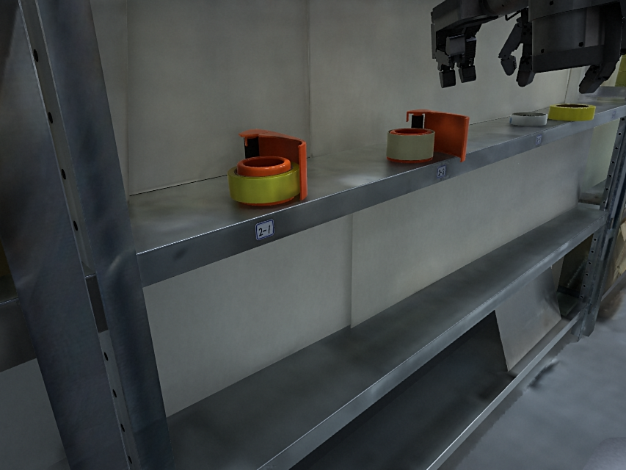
| farther of the orange tape dispenser near (442, 123) and the yellow tape roll near (288, 180) | orange tape dispenser |
| the empty tape roll near (517, 120) depth value (centimeters) | 113 |
| est. distance the yellow tape roll near (288, 180) to the empty tape roll near (517, 120) (centimeters) | 81 |
| farther one between point (511, 368) and point (427, 330) | point (511, 368) |
| farther from lens, point (262, 152) or point (421, 296) | point (421, 296) |
| estimated depth of point (449, 70) (centimeters) | 80 |
